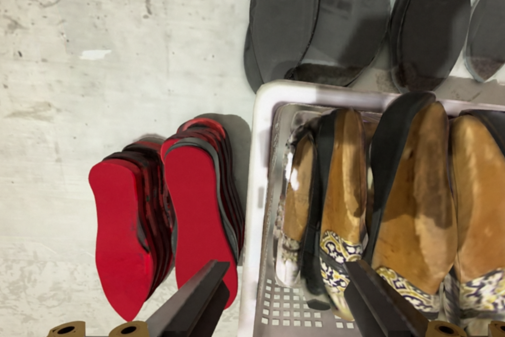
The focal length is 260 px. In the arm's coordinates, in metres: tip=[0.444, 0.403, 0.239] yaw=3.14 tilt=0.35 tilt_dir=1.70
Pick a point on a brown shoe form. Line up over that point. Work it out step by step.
Brown shoe form: at (411, 235)
Going straight down, the gripper lands at: (278, 158)
Offset right in the image ≈ 0.086 m
Offset up in the image ≈ 0.013 m (measured parallel to the ground, though from here the point appears below the landing spot)
Image right, in the arm's axes = (cos(yaw), sin(yaw)) = (cos(3.14), sin(3.14)) = (-1.000, 0.002)
Image up, in the arm's axes = (-sin(yaw), cos(yaw)) = (-0.002, -1.000)
Move = offset right * image right + offset up * image up = 0.086 * (-1.000, 0.002) + 0.013 * (-0.002, -1.000) = (-0.086, -0.013) m
Target = tip + move = (0.444, 0.403) + (-0.086, -0.013) = (0.358, 0.390) m
Distance to move = sqrt((-0.086)^2 + (-0.013)^2) = 0.087 m
Lined up already (within 0.02 m)? 0.087 >= 0.02, so no
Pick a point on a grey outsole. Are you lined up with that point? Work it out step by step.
Grey outsole: at (423, 23)
Going straight down, the gripper lands at: (278, 158)
Offset right in the image ≈ 0.185 m
Offset up in the image ≈ 0.180 m
Image right, in the arm's axes = (cos(yaw), sin(yaw)) = (cos(3.14), sin(3.14)) = (-1.000, 0.002)
Image up, in the arm's axes = (-sin(yaw), cos(yaw)) = (-0.002, -1.000)
Move = offset right * image right + offset up * image up = 0.185 * (-1.000, 0.002) + 0.180 * (-0.002, -1.000) = (-0.185, -0.180) m
Target = tip + move = (0.444, 0.403) + (-0.185, -0.180) = (0.259, 0.223) m
Distance to move = sqrt((-0.185)^2 + (-0.180)^2) = 0.258 m
Lined up (within 0.02 m)? 0.258 >= 0.02, so no
